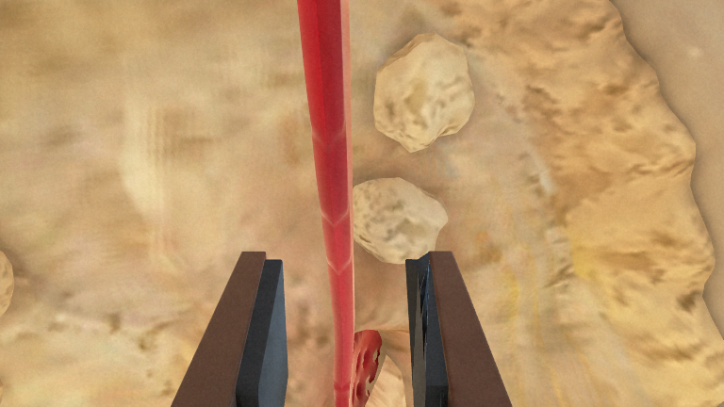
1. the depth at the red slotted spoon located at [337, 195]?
Roughly 5.6 in from the viewpoint.
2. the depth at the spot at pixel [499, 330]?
Roughly 12.3 in from the viewpoint.
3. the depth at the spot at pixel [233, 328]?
Roughly 4.5 in from the viewpoint.
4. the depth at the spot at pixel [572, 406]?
Roughly 12.5 in from the viewpoint.
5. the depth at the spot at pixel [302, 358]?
Roughly 9.9 in from the viewpoint.
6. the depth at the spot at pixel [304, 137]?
Roughly 9.8 in from the viewpoint.
